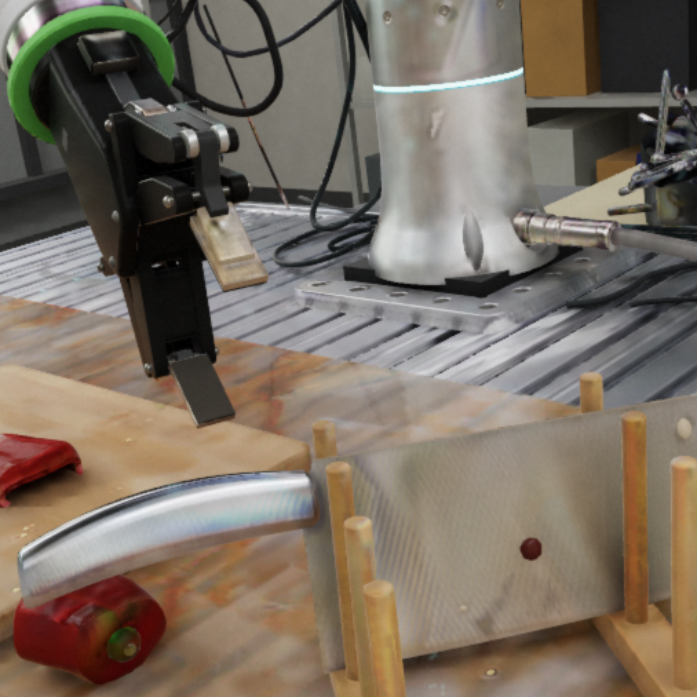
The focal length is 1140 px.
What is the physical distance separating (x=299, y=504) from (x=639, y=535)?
13.2cm

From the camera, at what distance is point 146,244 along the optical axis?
53.8 centimetres

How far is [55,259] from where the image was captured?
1.29 m

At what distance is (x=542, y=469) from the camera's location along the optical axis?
46.2 centimetres

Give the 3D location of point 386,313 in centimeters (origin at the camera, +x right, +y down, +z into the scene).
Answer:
(3.1, -2.8, 92.6)

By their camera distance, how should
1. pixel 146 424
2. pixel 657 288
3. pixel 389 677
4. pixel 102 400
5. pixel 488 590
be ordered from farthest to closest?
pixel 657 288
pixel 102 400
pixel 146 424
pixel 488 590
pixel 389 677

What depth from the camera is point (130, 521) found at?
0.43 meters

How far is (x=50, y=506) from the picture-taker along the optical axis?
24.52 inches

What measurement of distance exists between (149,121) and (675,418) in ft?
0.83

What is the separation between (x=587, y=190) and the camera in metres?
1.43

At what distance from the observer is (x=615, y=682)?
0.44 metres

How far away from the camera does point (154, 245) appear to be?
54.2 cm

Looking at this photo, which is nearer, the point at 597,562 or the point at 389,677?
the point at 389,677

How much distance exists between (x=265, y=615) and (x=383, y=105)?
0.52 metres

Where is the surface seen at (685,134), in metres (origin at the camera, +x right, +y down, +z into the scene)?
(0.350, -0.222, 1.200)

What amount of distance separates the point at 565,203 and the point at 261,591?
36.69 inches

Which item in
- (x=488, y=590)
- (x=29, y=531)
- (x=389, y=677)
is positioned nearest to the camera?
(x=389, y=677)

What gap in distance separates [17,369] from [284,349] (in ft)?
0.67

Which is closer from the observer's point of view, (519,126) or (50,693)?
(50,693)

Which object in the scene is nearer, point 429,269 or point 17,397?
point 17,397

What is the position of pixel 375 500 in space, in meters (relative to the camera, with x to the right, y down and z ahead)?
(0.011, 0.061, 0.453)

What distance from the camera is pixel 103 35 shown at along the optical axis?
0.55m

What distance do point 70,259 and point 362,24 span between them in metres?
0.50
